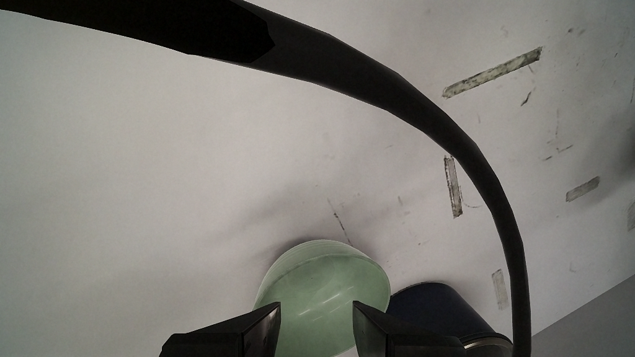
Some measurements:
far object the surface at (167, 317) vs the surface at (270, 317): surface at (167, 317)
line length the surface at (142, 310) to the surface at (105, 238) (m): 0.087
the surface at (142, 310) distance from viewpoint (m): 0.252
